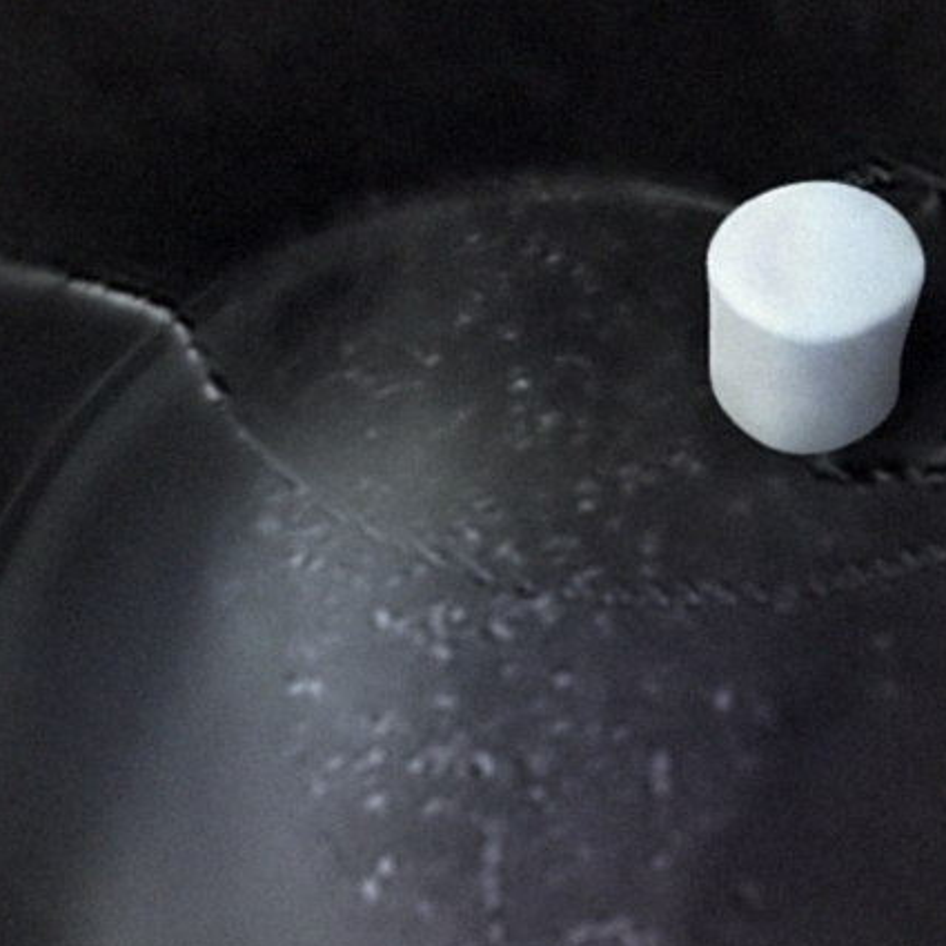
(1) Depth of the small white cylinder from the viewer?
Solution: 121 mm.
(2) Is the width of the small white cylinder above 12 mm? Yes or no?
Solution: Yes.
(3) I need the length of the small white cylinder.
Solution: 37 mm.
